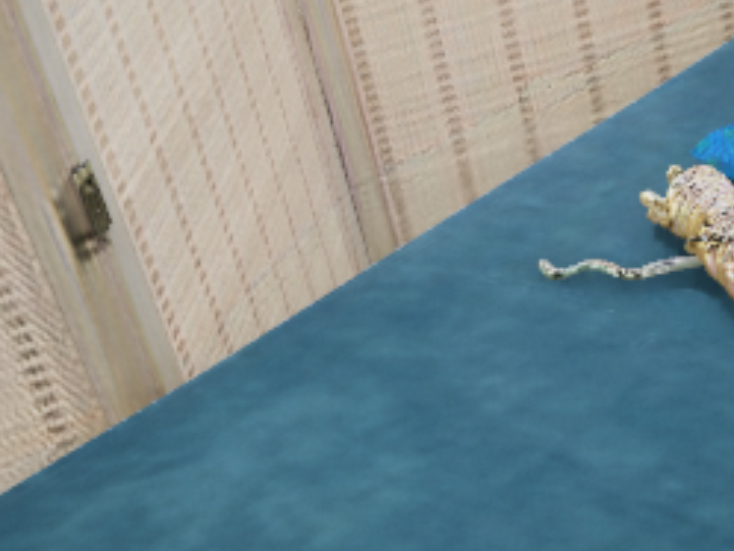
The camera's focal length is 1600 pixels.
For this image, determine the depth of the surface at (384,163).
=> Around 139.0 cm.
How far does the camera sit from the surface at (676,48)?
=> Around 139.0 cm.
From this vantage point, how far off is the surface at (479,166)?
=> Around 140.7 cm.
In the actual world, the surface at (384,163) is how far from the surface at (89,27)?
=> Around 51.3 cm.
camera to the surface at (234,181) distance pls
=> Around 110.3 cm.
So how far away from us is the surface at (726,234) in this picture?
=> Around 84.1 cm.
